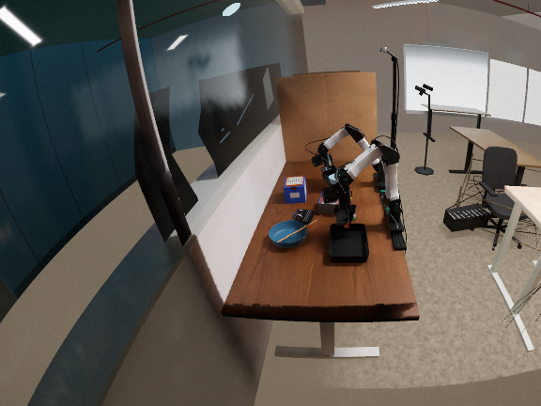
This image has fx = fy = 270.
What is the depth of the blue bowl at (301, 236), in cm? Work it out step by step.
Real size ≈ 19.9 cm
Edge pixels: (268, 234), (306, 234)
Apparent size = 306 − 268 = 38 px
Depth = focal length × real size / apparent size = 270 × 19.9 / 38 = 141.4 cm
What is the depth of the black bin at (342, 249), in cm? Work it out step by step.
Real size ≈ 19.1 cm
Edge pixels: (329, 243), (368, 243)
Apparent size = 368 − 329 = 39 px
Depth = focal length × real size / apparent size = 270 × 19.1 / 39 = 132.2 cm
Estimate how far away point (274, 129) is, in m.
1.99
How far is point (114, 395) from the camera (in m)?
0.42
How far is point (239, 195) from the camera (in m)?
1.26
